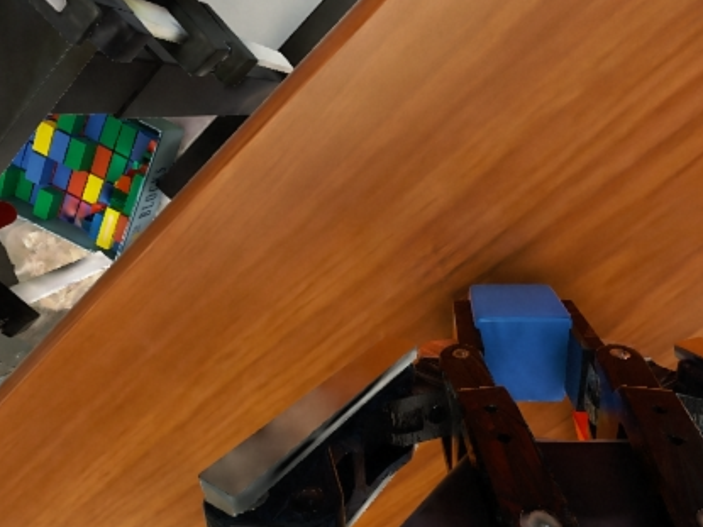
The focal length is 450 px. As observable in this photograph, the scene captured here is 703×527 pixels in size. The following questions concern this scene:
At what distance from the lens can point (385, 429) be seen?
11.8cm

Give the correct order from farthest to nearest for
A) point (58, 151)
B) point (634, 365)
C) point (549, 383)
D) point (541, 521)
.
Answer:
point (58, 151), point (549, 383), point (634, 365), point (541, 521)

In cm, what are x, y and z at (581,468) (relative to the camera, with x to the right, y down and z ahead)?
(4.3, 3.8, 7.9)

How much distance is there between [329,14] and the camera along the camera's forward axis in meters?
0.784

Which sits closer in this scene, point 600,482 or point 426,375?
point 600,482

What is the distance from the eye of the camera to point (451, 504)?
0.076m

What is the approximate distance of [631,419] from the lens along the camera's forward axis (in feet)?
0.269

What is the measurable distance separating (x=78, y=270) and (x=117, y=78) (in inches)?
6.93

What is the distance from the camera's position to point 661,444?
7.4 centimetres

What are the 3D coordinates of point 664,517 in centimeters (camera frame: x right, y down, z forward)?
(4.8, 3.9, 6.4)

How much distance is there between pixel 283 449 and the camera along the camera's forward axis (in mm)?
84

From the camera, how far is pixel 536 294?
0.491 feet

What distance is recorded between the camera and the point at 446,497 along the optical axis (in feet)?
0.253

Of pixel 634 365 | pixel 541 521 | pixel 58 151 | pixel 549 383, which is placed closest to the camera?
pixel 541 521

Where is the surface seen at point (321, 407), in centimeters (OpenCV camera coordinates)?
(-0.5, 3.0, 9.5)

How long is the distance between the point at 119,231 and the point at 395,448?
988 millimetres

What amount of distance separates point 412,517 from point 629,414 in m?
0.047

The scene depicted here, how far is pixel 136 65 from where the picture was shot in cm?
43.7

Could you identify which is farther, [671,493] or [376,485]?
[376,485]

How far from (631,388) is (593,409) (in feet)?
0.096

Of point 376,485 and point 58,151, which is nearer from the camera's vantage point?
point 376,485

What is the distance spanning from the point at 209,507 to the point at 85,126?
3.432ft

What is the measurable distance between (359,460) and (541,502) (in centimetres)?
4.5
